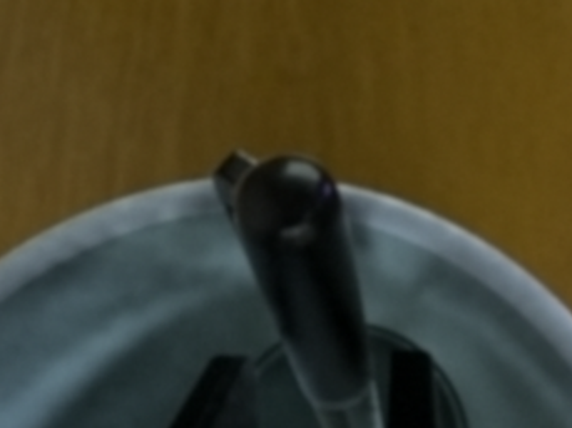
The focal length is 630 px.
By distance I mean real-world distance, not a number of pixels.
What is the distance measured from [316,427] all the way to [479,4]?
143mm

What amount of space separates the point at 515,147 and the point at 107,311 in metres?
0.14

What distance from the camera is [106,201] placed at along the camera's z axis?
21.4 cm

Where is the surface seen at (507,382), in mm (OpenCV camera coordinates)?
(36, 27, 99)

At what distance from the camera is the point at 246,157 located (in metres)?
0.07

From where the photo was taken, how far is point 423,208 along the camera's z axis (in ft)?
0.63

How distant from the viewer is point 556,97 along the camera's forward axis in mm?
191

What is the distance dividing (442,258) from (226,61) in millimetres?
157

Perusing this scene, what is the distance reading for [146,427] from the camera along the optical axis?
0.14 metres

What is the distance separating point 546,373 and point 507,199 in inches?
4.76

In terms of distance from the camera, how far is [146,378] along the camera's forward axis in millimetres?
129

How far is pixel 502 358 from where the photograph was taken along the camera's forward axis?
0.301 ft

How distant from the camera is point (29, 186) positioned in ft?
0.72

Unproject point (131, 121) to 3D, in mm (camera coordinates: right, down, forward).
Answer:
(-48, -31, 217)

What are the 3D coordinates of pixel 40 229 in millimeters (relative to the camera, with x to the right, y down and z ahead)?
(-74, 4, 216)

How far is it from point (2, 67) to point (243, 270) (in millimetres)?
162

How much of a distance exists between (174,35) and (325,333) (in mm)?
168

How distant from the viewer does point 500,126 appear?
0.19 meters
